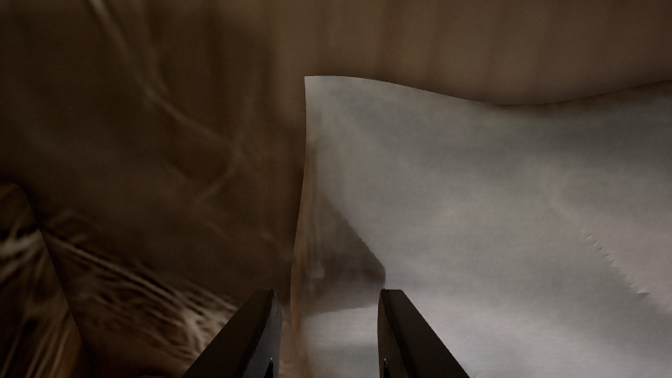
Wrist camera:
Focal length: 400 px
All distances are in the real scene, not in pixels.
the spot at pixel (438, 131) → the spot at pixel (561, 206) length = 3cm
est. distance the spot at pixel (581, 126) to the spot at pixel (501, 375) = 8cm
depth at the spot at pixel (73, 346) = 11cm
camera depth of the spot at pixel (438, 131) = 8cm
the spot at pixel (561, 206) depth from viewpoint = 9cm
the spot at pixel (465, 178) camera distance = 8cm
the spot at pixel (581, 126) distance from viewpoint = 8cm
